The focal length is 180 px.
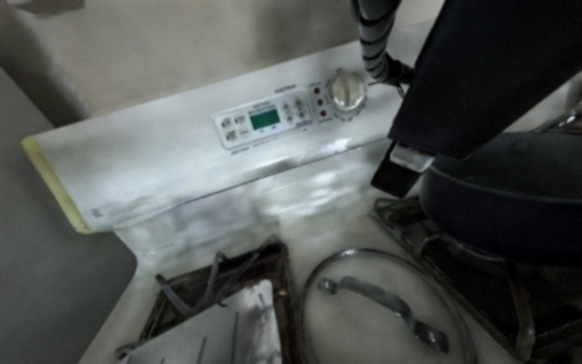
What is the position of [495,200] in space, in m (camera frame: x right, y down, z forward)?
(0.180, 0.016, 0.155)

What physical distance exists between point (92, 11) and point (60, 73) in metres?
0.14

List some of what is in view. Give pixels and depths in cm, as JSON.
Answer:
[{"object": "grate", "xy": [518, 291], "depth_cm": 15.6}, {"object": "oven knob", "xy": [352, 91], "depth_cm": 25.5}]

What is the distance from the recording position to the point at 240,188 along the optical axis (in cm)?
35.0

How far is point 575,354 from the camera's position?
0.460 feet

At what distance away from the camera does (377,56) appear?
7.8 centimetres

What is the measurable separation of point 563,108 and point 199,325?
4.522 feet

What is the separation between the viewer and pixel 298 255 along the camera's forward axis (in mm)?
292

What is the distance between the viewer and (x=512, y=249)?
16.3 centimetres

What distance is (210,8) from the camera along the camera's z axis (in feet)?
1.23

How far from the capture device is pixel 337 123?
0.942ft

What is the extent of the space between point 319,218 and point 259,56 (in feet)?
1.34

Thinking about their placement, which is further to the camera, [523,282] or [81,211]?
[81,211]

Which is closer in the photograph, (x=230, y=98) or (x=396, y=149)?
(x=396, y=149)

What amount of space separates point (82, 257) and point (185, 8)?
50.9 cm

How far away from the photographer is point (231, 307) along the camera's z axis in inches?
8.06

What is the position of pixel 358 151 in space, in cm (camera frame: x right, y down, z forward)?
(14.0, -6.2, 36.4)

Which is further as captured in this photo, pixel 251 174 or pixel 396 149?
pixel 251 174
